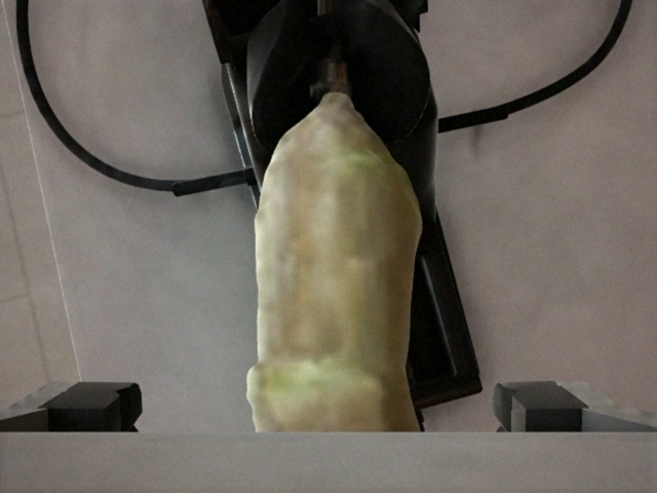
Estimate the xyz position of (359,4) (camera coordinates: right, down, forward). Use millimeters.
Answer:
(8, -60, 149)

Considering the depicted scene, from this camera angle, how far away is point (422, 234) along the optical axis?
225mm

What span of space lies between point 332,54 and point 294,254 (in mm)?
62

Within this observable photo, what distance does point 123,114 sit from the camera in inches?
10.34

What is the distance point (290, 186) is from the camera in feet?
0.449

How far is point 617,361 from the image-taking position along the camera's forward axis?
251 millimetres

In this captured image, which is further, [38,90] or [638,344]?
[638,344]

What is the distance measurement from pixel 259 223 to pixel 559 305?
0.161 m

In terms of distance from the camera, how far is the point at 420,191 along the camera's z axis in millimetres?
206

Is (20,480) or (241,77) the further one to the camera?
(241,77)

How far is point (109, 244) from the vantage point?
0.843 feet

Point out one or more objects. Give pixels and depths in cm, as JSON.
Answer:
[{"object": "pale lumpy handle", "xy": [324, 259], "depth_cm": 12.8}]

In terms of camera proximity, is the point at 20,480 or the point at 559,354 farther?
the point at 559,354

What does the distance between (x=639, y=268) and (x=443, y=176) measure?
0.091 meters

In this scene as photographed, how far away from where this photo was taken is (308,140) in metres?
0.138

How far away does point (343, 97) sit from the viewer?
153 millimetres

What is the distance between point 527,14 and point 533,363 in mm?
153

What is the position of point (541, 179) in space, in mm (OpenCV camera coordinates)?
(92, -29, 259)
